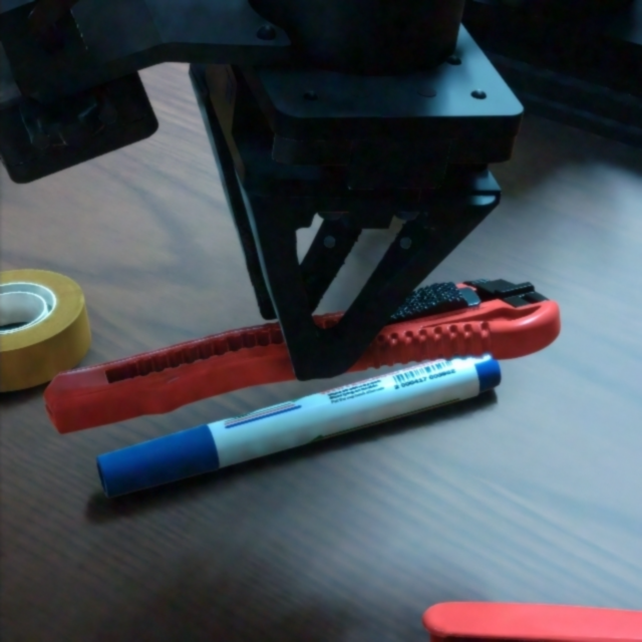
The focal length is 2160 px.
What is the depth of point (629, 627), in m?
0.60
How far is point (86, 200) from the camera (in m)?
0.88
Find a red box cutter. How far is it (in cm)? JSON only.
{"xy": [151, 374], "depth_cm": 61.2}
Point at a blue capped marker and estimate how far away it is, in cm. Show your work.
Position in the image: (286, 434)
Endpoints: (215, 445), (499, 366)
Apparent size = sqrt((499 - 215)**2 + (445 - 366)**2) = 295 px
Physical size ~ 10.0 cm
Distance from the camera = focal length * physical size / apparent size = 2160 * 10.0 / 295 = 73.2 cm
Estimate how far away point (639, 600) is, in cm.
64.2
